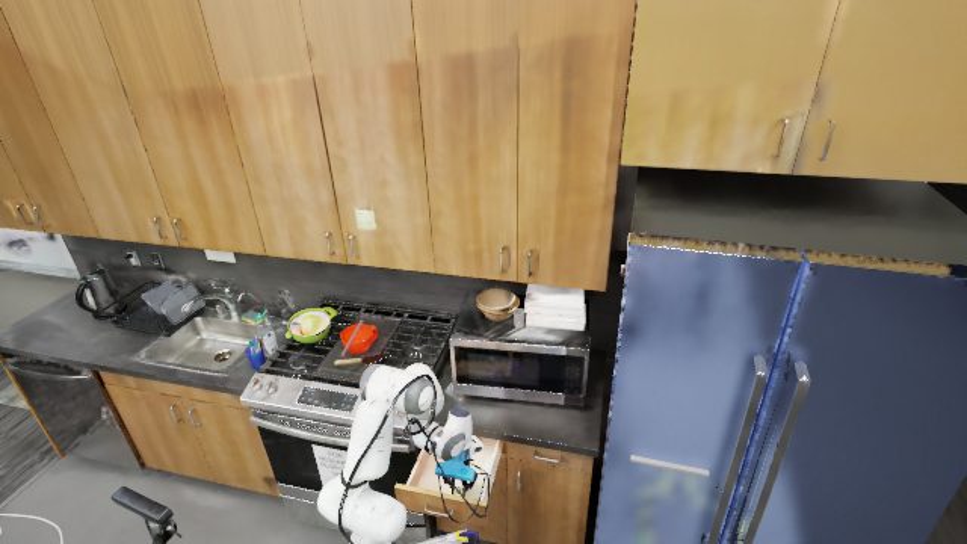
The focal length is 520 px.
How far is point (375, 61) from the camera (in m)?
1.73
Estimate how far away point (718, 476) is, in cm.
157.4
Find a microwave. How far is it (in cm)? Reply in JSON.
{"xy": [526, 372], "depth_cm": 204.4}
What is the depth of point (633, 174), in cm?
200.3
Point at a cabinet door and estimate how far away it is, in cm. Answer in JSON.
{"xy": [127, 197], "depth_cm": 230.8}
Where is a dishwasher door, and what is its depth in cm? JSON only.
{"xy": [92, 384], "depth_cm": 254.6}
